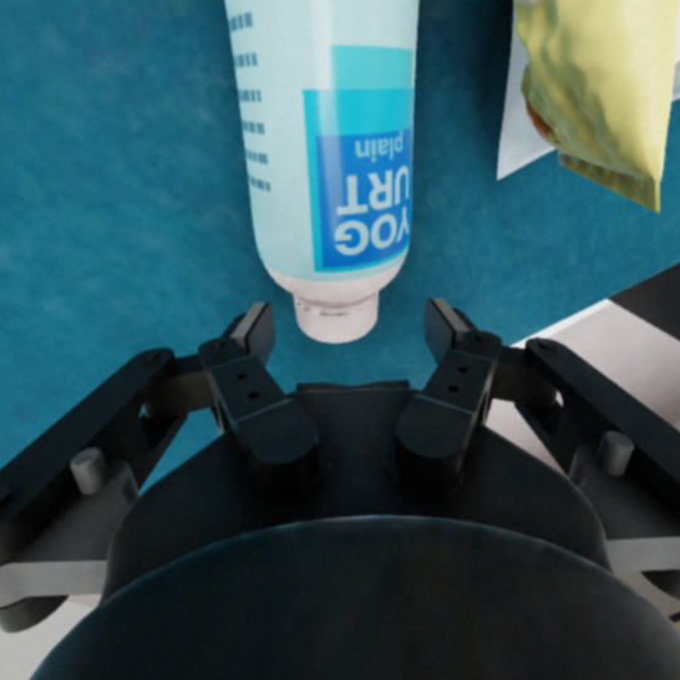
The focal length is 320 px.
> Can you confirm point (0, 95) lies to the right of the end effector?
no
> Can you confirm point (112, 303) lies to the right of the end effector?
no
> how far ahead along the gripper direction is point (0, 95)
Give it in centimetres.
roughly 1.0 centimetres
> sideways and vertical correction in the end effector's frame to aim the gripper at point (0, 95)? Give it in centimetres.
13.8 centimetres to the left, 9.4 centimetres up
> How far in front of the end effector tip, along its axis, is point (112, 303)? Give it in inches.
roughly 1.0 inches
